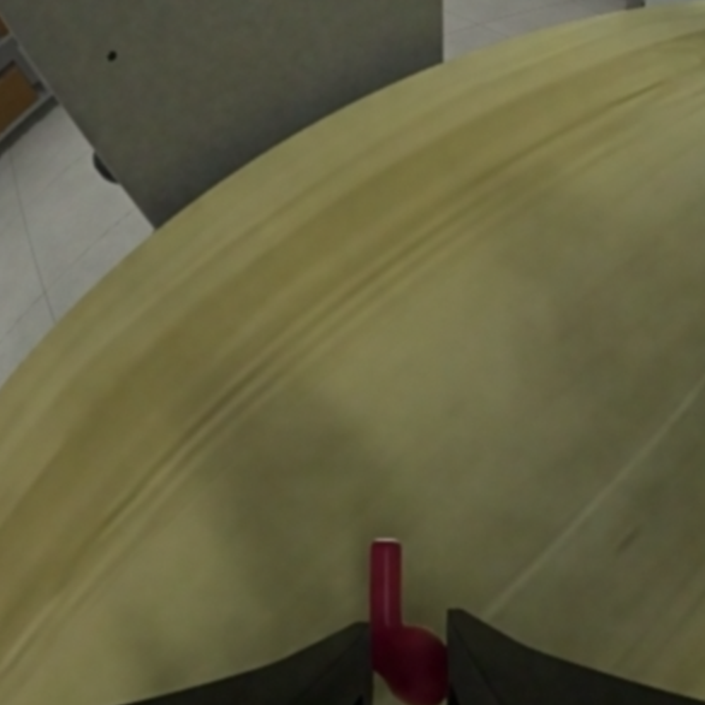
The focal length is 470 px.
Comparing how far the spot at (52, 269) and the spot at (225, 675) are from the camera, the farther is the spot at (52, 269).
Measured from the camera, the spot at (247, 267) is 167 mm away.
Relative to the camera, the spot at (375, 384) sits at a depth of 138 mm.
